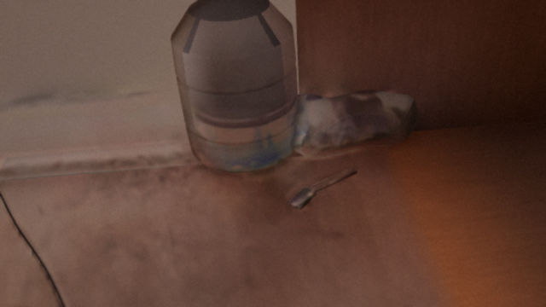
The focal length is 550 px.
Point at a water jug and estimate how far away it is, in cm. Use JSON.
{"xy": [231, 76], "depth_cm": 102.9}
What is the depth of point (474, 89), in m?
1.205
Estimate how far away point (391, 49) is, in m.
1.140
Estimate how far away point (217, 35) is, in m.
1.013
